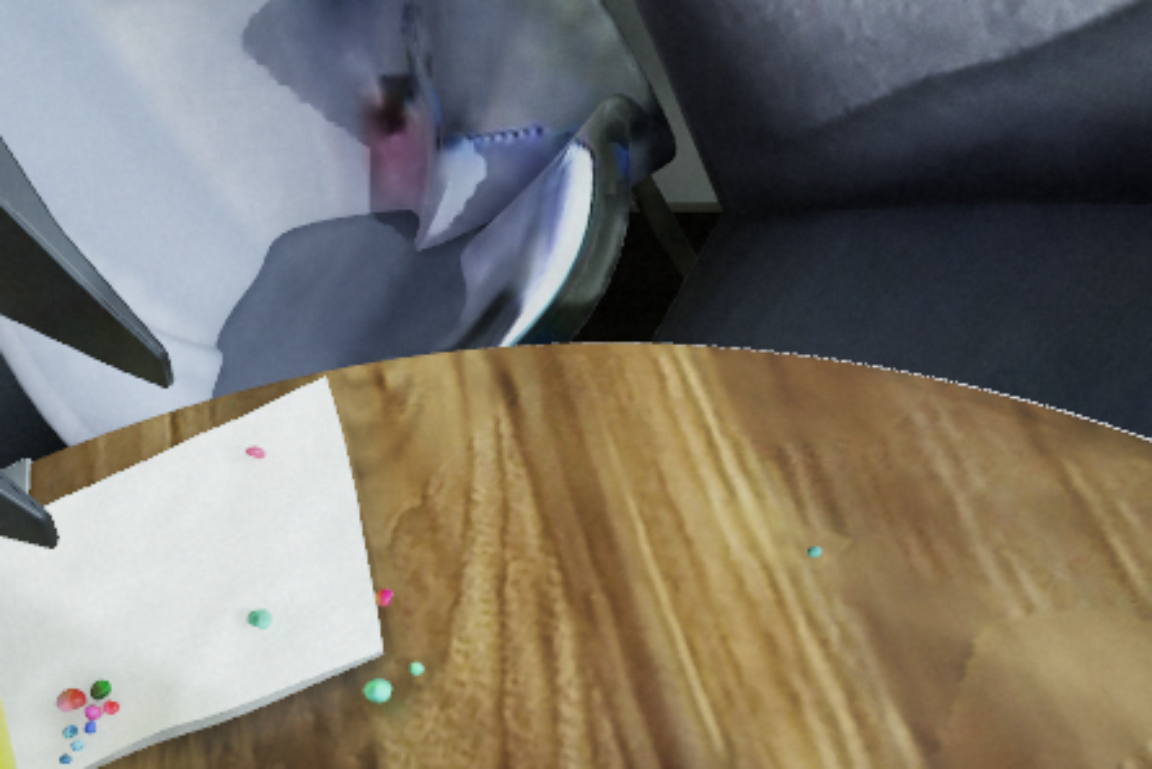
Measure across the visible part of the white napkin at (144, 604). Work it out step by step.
Actual size ≈ 12.0 cm
Opposite edges: (0, 667), (359, 513)
Size in the image = √((359 - 0)² + (667 - 513)²) = 391 px
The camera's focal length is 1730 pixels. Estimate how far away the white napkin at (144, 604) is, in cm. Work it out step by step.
Depth = focal length × actual size / size in the image = 1730 × 12.0 / 391 = 53.1 cm
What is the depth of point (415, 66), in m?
1.913
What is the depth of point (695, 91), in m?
1.558
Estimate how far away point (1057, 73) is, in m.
1.339
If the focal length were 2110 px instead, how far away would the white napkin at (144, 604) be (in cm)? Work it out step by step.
Depth = focal length × actual size / size in the image = 2110 × 12.0 / 391 = 64.8 cm
